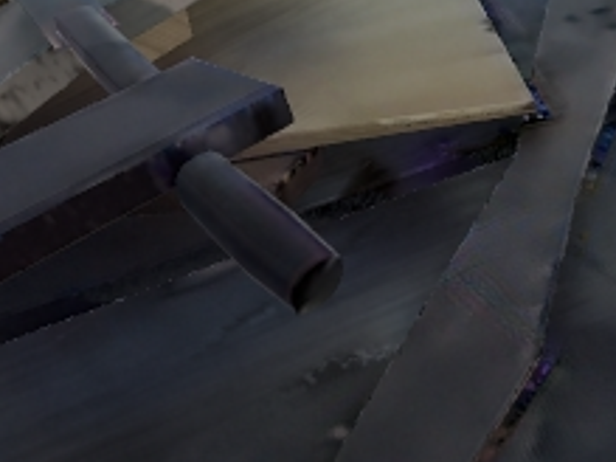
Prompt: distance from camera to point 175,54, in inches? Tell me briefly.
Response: 13.8 inches.

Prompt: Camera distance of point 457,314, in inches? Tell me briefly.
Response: Depth: 10.5 inches.

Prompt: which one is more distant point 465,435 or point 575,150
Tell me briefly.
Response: Farther: point 575,150

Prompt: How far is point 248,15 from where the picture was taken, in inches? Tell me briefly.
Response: Roughly 14.8 inches.

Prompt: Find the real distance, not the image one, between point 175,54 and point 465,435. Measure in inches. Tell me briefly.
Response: Somewhere around 9.0 inches.

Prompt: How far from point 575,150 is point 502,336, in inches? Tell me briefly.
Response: Somewhere around 4.6 inches.

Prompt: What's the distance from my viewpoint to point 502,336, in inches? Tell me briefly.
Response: It's about 10.1 inches away.

